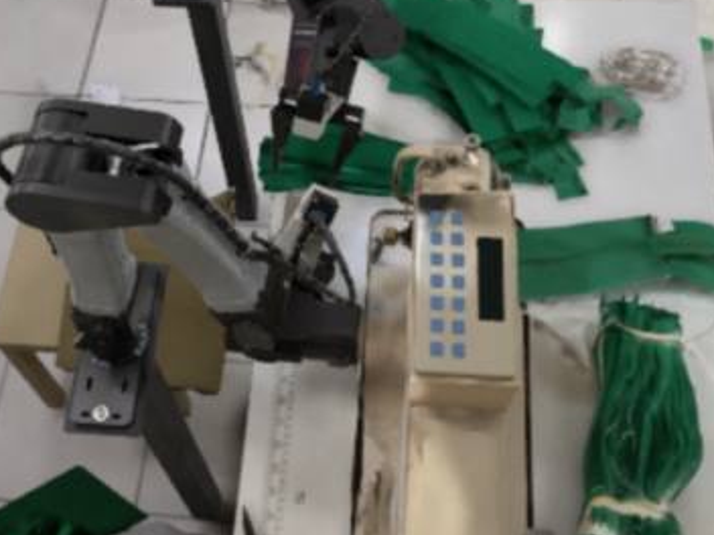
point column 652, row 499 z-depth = 101 centimeters
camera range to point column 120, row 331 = 101 centimeters
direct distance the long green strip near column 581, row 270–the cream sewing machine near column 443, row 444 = 39 centimeters
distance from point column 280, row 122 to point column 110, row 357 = 33 centimeters
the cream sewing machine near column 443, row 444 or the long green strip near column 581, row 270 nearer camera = The cream sewing machine
